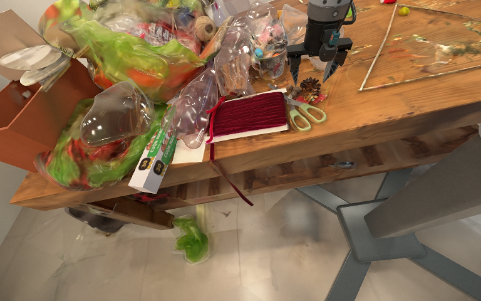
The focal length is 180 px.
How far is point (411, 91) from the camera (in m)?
0.450
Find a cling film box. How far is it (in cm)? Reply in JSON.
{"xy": [156, 150], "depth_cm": 49.5}
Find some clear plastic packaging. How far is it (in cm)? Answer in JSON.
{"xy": [191, 116], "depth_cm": 49.0}
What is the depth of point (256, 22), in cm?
60.3
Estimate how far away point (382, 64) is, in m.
0.517
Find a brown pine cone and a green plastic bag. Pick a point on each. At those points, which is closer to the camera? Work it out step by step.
Brown pine cone: at (313, 88), depth: about 48.8 cm
Green plastic bag: at (190, 242), depth: about 111.6 cm
Comparison: 48.8 < 111.6
Closer to the camera: brown pine cone
